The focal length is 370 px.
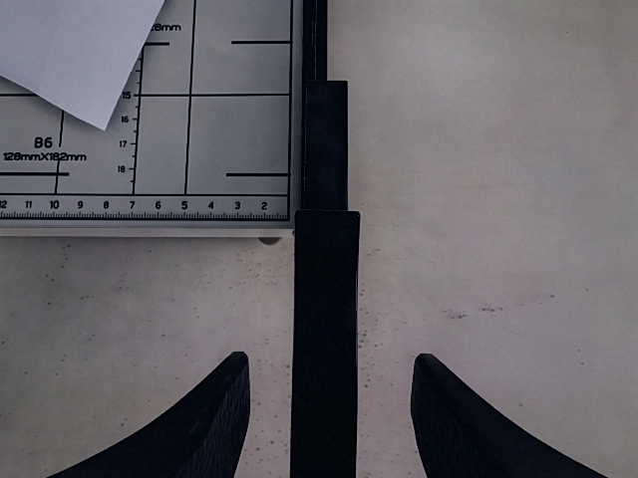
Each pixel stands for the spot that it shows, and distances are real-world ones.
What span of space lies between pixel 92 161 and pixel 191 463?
0.396 feet

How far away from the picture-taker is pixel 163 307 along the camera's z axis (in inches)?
6.78

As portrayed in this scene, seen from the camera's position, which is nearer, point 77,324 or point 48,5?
point 48,5

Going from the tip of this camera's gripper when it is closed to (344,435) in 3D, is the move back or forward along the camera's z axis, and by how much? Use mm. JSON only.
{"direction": "back", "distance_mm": 20}

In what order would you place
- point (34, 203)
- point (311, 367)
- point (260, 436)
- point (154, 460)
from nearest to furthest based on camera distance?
point (154, 460)
point (311, 367)
point (34, 203)
point (260, 436)

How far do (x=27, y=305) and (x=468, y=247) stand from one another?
0.207 m

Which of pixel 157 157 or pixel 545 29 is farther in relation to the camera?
pixel 545 29

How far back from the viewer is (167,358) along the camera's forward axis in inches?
6.68

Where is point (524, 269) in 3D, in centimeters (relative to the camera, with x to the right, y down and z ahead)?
(9.4, 1.4, 17.0)

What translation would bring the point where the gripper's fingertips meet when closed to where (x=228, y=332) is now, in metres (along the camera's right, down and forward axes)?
(-0.045, -0.002, 0.051)

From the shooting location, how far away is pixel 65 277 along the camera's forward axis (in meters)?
0.175

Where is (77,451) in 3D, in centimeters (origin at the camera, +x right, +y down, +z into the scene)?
(-10.8, 9.5, 16.6)

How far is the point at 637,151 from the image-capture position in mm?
175

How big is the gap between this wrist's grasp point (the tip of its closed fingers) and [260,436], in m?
0.070

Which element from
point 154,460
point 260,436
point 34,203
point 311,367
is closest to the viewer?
point 154,460

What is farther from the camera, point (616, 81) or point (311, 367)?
point (616, 81)

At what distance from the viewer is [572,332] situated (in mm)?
167

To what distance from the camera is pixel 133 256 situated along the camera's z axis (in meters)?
0.175

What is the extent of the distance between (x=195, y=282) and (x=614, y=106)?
21.5cm

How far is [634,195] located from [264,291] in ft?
0.582

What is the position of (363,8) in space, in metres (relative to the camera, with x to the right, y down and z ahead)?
(0.022, -0.115, 0.185)

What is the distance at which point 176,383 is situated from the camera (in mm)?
169

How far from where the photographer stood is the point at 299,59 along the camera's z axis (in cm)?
14.6

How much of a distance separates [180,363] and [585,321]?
184mm

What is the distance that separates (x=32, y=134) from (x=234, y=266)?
0.094 metres

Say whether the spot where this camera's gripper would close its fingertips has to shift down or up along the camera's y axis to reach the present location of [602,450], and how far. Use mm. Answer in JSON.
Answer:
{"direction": "down", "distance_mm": 47}

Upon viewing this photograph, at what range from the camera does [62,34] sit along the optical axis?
14.6 centimetres
